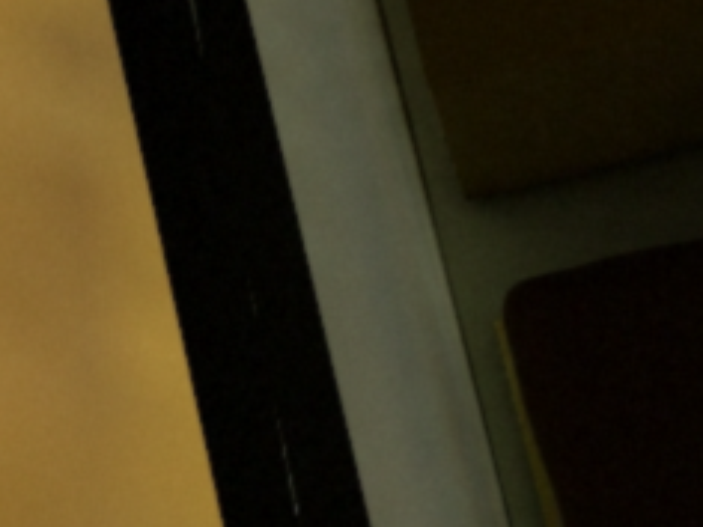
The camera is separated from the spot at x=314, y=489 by 0.51 meters.
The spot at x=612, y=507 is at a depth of 1.14 meters.
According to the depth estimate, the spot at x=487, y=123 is 1.21 meters from the camera.
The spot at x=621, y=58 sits 1.17 meters from the camera.
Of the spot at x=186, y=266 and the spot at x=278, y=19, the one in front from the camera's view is the spot at x=186, y=266.
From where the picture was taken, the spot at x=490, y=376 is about 1.30 meters away.
